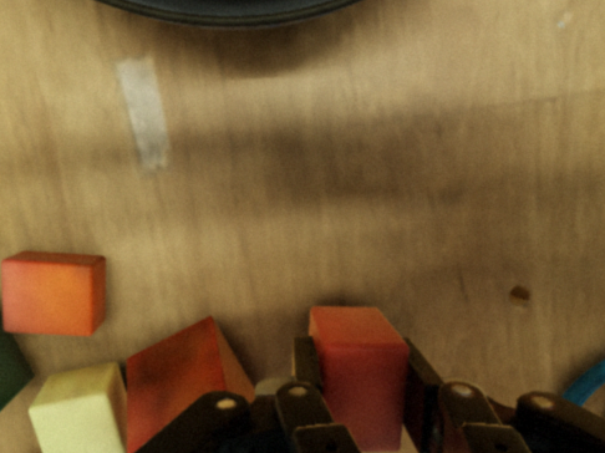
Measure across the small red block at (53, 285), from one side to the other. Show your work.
Physical size ≈ 3.1 cm
Edge pixels: (53, 252), (53, 334)
Apparent size = 334 - 252 = 82 px
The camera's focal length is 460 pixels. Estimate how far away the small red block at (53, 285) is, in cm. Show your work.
Depth = focal length × physical size / apparent size = 460 × 3.1 / 82 = 17.4 cm
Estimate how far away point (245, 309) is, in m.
0.191
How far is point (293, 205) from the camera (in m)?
0.184
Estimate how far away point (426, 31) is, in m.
0.175
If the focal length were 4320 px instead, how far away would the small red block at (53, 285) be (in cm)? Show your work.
Depth = focal length × physical size / apparent size = 4320 × 3.1 / 82 = 163.3 cm
